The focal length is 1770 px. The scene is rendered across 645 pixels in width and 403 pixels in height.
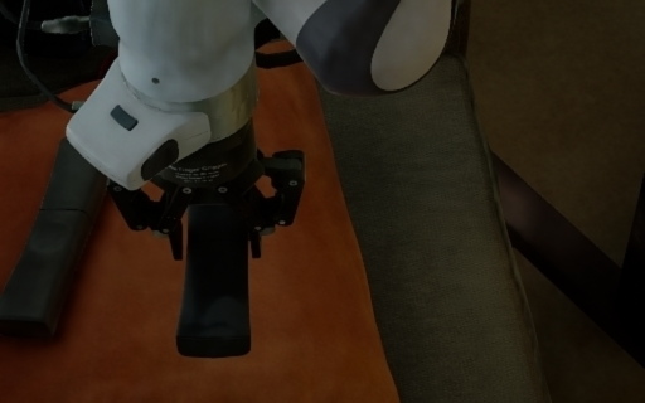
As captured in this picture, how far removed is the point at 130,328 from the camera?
1.428m

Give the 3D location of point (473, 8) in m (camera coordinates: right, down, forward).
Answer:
(0.204, -0.262, 2.392)

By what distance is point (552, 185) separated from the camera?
2.212 metres

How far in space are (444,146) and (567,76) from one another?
0.614m

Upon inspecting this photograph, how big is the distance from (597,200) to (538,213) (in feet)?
0.531

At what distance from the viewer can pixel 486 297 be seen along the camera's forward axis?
1623mm

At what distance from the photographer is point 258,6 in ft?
3.647

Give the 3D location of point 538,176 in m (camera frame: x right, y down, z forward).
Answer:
(0.272, -0.031, 2.221)

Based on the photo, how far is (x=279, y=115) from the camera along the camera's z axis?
1.588m

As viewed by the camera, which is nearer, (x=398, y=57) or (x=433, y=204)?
(x=398, y=57)

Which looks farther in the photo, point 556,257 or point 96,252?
point 556,257

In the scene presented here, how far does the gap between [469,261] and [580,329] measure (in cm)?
47.4

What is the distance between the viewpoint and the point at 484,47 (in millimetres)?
2350

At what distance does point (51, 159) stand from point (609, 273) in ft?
2.449

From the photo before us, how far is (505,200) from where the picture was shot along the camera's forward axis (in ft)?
6.807

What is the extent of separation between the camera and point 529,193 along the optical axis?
208.1cm

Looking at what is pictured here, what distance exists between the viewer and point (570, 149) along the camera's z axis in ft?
7.369

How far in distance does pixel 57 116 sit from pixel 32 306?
22.8cm

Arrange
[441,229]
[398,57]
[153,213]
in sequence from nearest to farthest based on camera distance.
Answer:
1. [398,57]
2. [153,213]
3. [441,229]

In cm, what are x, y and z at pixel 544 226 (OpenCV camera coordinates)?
(25.9, 2.9, 205.3)

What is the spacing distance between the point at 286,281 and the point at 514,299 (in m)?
0.253

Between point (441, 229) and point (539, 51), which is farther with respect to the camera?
point (539, 51)

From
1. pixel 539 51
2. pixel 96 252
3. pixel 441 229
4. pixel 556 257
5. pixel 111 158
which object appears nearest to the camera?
pixel 111 158
